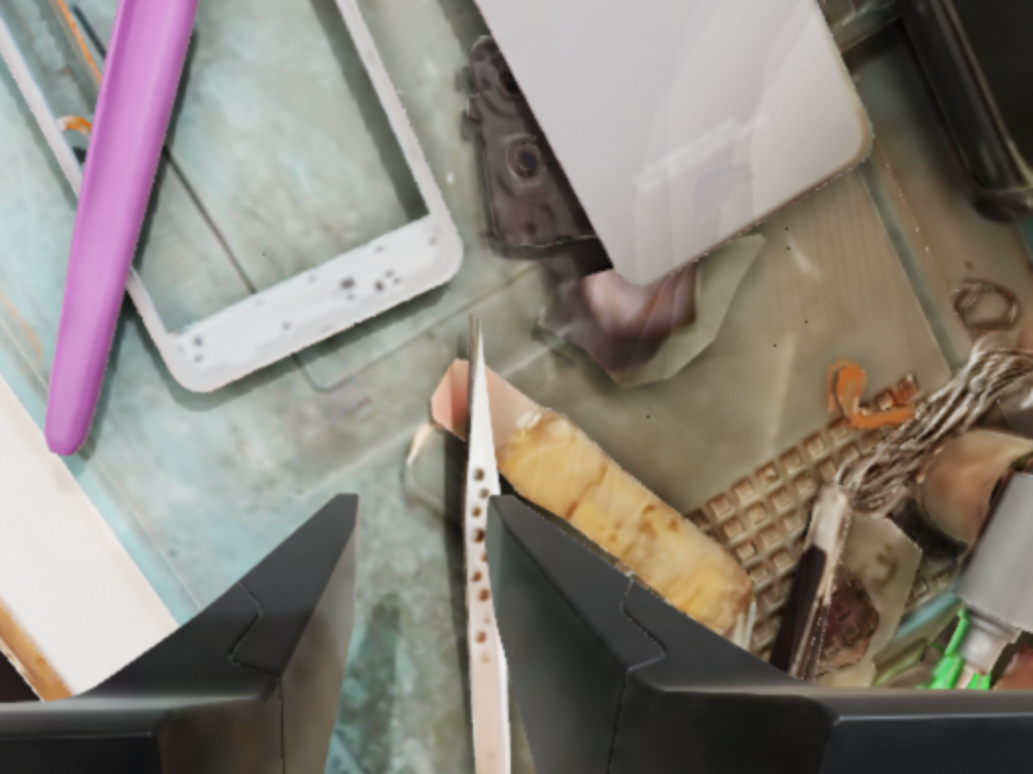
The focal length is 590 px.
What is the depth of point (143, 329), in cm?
14.2
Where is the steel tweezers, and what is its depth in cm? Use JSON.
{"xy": [495, 733], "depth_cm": 15.5}
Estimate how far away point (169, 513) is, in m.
0.147
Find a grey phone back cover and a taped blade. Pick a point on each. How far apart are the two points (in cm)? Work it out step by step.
Grey phone back cover: at (642, 26), depth ≈ 13.8 cm
Taped blade: at (685, 565), depth ≈ 15.4 cm
Gap in the image plane ≈ 13.2 cm
Depth gap = 15.4 - 13.8 = 1.6 cm
Straight-line distance = sqrt(gap in the image plane^2 + depth gap^2) = sqrt(13.2^2 + 1.6^2) = 13.3 cm
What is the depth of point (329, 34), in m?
0.139
